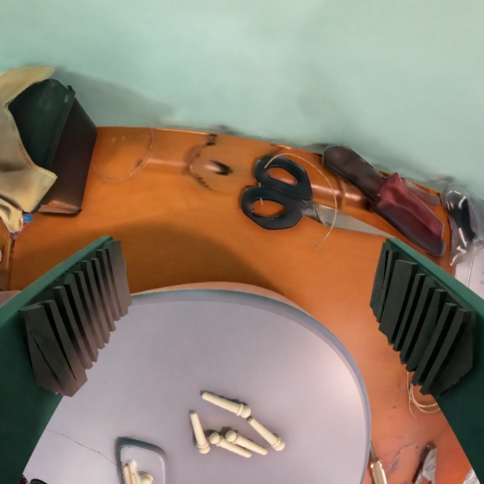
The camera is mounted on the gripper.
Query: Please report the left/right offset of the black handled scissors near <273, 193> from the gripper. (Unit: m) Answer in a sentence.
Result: Lining my fingers up with the black handled scissors near <273, 193> takes a sideways move of 0.019 m right.
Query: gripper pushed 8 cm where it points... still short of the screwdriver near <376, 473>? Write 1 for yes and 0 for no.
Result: 0
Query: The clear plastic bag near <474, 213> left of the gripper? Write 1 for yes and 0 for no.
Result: 0
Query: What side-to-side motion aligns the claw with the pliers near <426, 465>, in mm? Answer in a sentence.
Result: For the fingers to line up with the pliers near <426, 465>, the hand should shift 214 mm right.
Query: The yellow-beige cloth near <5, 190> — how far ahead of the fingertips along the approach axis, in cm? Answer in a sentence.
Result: The yellow-beige cloth near <5, 190> lies ahead of the gripper tips, along the gripper axis, by 6.3 cm.
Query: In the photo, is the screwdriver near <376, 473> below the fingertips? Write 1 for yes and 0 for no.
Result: 1.
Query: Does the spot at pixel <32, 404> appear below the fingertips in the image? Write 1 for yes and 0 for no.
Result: 1.
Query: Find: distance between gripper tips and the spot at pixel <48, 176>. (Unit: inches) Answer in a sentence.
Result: The spot at pixel <48, 176> is located 6.0 in from the end effector's fingertips.
